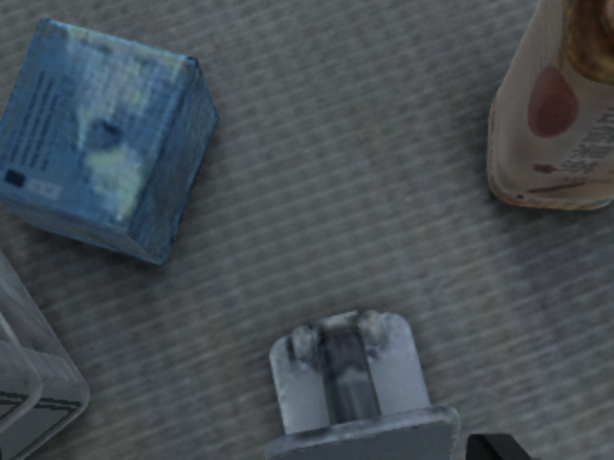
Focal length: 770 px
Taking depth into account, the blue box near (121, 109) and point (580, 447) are 24.9 cm apart.
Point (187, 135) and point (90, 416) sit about 13.8 cm from each other.
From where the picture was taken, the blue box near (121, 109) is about 32.4 cm away.
